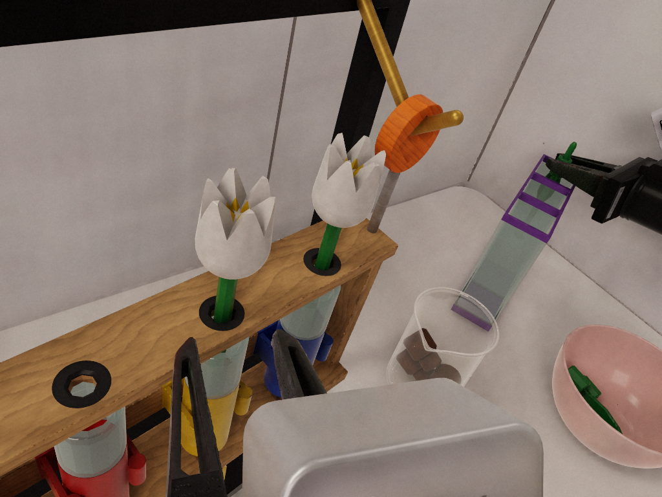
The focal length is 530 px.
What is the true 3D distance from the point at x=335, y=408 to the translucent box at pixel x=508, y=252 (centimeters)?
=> 50.5
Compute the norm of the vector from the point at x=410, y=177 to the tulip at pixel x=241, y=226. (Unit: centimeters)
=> 59.6
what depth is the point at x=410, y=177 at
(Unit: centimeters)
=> 75.1
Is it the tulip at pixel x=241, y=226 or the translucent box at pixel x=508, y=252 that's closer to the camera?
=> tulip
